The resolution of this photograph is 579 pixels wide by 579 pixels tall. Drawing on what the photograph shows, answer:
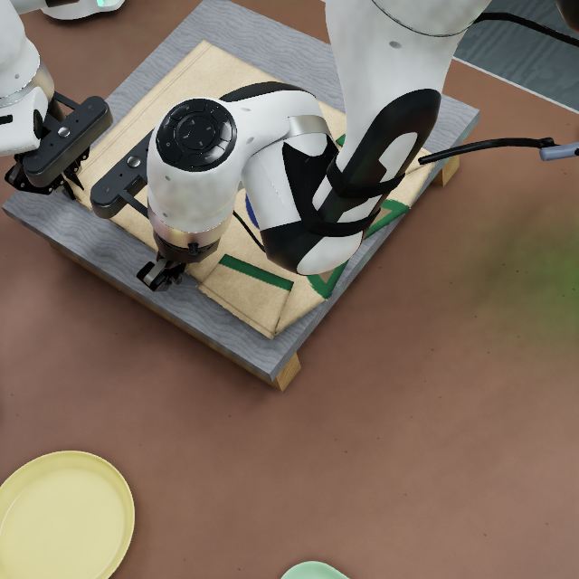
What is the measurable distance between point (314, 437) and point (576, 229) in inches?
16.95

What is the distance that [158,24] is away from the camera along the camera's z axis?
1.630 m

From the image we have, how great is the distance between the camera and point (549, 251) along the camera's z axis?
1.302 meters

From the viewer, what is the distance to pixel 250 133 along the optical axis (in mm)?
908

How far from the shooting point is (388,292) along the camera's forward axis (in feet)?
4.292

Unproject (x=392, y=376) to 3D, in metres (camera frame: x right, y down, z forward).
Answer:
(0.124, 0.106, 1.247)

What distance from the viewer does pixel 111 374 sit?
1.311 m

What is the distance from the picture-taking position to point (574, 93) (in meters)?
2.384

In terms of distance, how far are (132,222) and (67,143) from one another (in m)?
0.181

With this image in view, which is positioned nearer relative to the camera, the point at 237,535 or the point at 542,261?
the point at 237,535

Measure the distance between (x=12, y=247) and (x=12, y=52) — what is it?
43.1 centimetres

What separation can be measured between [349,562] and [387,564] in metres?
0.042

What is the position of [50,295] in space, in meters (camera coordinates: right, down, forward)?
(-0.324, 0.008, 1.391)

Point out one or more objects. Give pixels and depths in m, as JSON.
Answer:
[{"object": "grey platform", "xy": [80, 228], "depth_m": 1.305}]

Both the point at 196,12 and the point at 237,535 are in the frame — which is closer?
the point at 237,535

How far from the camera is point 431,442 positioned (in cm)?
119.5

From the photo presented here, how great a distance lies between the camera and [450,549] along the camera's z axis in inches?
44.39

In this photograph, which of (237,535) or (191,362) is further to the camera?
(191,362)
